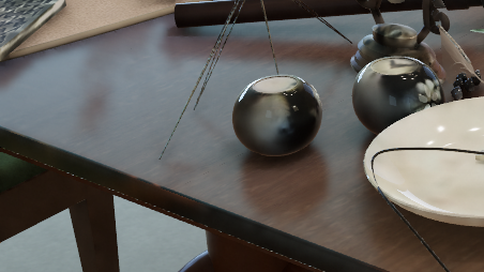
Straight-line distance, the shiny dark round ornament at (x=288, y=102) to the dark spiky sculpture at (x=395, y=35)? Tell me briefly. Just about 0.6 ft.
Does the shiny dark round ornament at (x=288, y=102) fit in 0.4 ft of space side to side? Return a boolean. True
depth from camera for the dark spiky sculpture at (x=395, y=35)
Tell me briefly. Roughly 6.3 ft.
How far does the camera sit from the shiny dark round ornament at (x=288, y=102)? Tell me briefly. It's roughly 5.9 ft from the lens.
